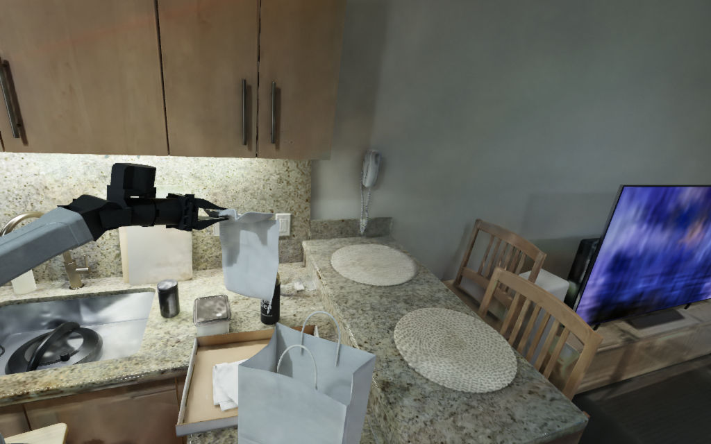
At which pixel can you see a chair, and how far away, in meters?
(569, 321), 1.191 meters

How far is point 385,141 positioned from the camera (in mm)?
1710

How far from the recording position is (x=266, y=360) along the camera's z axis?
73.8cm

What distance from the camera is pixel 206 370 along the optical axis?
106.6cm

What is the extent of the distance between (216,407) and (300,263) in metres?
0.86

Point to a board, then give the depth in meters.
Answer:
(126, 270), 1.444 meters

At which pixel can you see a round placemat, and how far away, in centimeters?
(429, 336), 113.9 centimeters

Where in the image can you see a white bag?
(269,394)

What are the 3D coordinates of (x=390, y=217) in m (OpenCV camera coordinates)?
(0.188, -0.024, 1.875)

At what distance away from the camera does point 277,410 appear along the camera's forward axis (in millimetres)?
690

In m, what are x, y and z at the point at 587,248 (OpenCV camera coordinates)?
(1.298, 0.150, 1.964)

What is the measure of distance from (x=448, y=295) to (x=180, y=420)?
0.98 metres

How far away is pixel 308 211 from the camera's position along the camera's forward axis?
1.69 meters

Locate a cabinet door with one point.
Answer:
(205, 41)

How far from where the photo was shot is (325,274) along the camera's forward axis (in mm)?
1452

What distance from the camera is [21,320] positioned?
1323 mm

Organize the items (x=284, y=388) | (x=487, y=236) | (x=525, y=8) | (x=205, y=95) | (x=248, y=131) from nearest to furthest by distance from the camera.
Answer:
(x=284, y=388), (x=205, y=95), (x=248, y=131), (x=525, y=8), (x=487, y=236)

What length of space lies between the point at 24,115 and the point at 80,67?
20.2cm

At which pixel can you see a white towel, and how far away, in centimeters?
(259,233), 84.7 centimeters

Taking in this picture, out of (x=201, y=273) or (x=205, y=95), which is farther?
(x=201, y=273)

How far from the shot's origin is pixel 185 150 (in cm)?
113.3

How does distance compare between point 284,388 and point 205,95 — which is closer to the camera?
point 284,388

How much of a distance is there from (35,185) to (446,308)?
1.57 m
